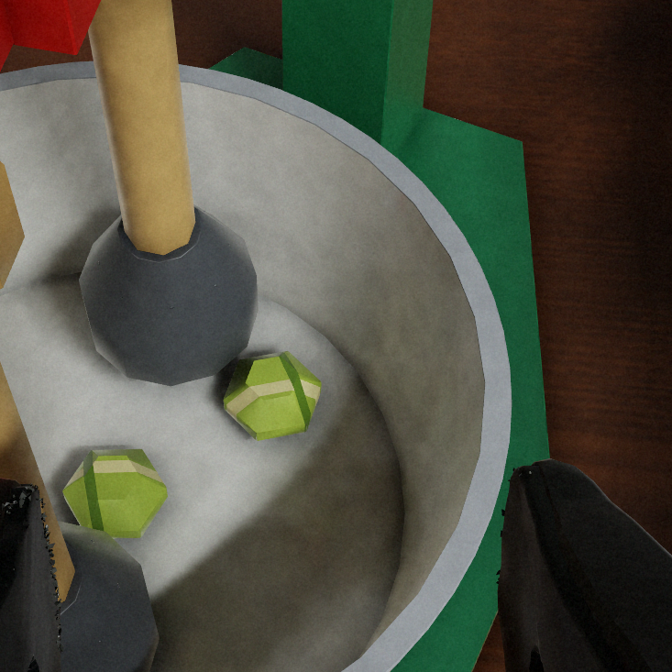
What is the distance between the camera and the spot at pixel x=659, y=68?
=> 13.4 in.
Please estimate how far the pestle at x=188, y=269 lies from the small green ball at x=272, y=403.
=> 1.2 in.
How far is the pestle at x=188, y=269 from me, looking through this camera?
=> 9.6 in.
Estimate the distance from the camera to the small green ball at x=272, y=403.
=> 10.1 in.
How far is the spot at pixel x=443, y=72 from the spot at pixel x=252, y=534?
=> 5.5 in.
Can you measure the spot at pixel x=391, y=592 to the spot at pixel x=169, y=438?
=> 2.1 in.
What's the camera depth reading for the spot at pixel x=83, y=371?
=> 10.7 in.
Hey, which is nearer the camera, the spot at pixel x=27, y=465 or the spot at pixel x=391, y=592?
=> The spot at pixel x=27, y=465.
